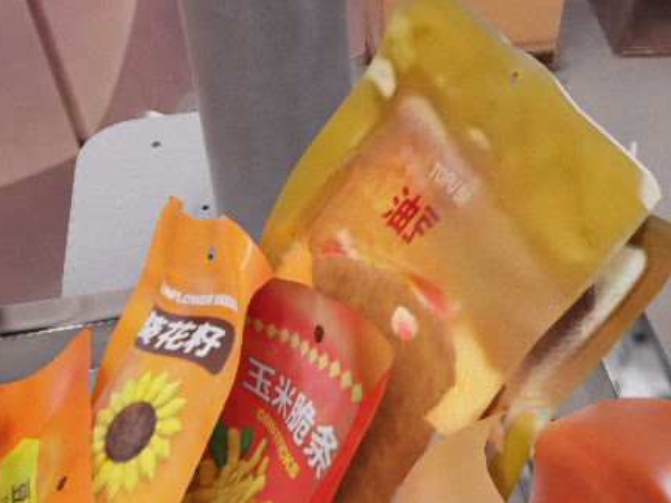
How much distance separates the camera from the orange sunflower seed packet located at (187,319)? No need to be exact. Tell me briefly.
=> Approximately 40cm.
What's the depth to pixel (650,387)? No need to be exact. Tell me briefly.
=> I'd say 28cm.
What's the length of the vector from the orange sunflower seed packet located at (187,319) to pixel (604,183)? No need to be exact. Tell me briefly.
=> Somewhere around 22cm.
